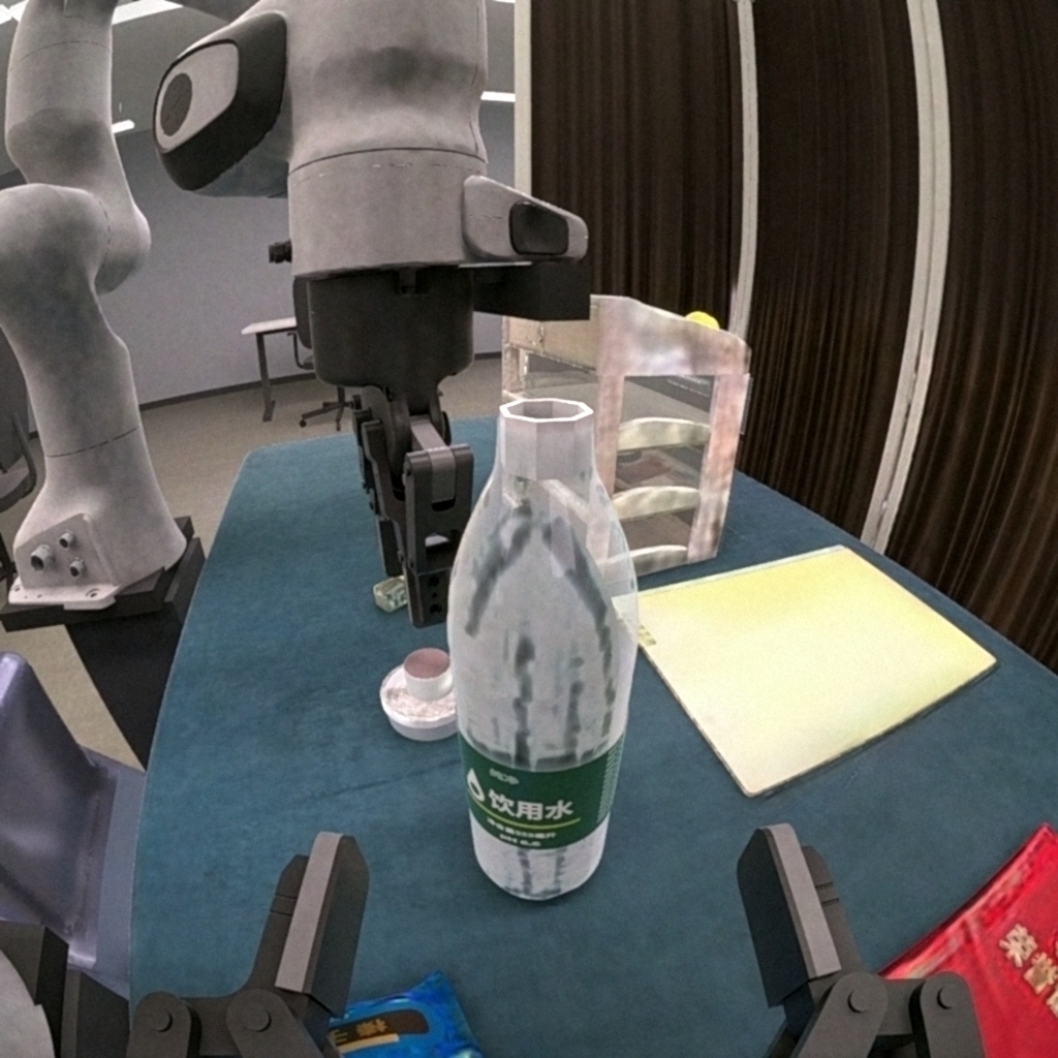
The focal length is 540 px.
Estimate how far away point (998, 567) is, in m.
0.587
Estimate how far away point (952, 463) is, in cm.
62.9
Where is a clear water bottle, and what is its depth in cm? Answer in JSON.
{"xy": [543, 694], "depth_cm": 14.7}
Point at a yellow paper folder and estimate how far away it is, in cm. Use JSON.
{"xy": [842, 666], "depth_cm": 35.6}
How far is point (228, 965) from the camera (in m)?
0.170
